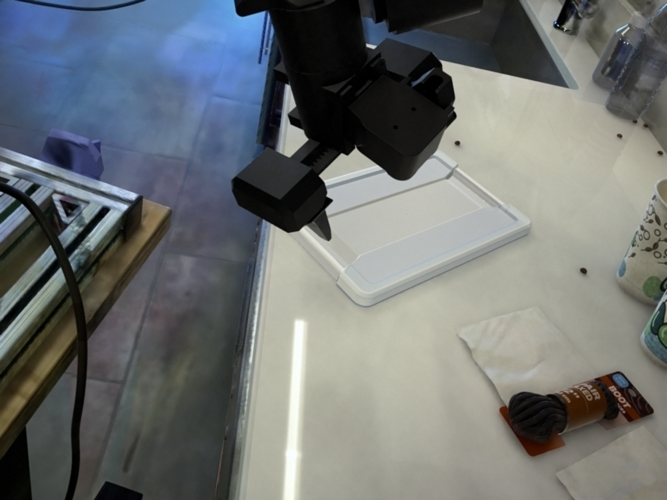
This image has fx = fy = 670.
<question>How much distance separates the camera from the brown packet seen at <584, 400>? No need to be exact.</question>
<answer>55 cm</answer>
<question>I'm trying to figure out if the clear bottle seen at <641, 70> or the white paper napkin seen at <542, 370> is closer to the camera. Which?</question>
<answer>The white paper napkin</answer>
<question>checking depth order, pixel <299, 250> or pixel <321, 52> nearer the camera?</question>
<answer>Pixel <321, 52></answer>
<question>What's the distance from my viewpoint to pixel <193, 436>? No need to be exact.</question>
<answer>145 cm</answer>
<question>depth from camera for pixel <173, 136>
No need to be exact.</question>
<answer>231 cm</answer>
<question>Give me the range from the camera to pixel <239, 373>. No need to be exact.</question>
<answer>60 cm</answer>
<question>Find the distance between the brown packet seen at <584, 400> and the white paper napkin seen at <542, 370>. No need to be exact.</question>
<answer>6 cm</answer>
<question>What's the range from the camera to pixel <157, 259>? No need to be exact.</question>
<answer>184 cm</answer>
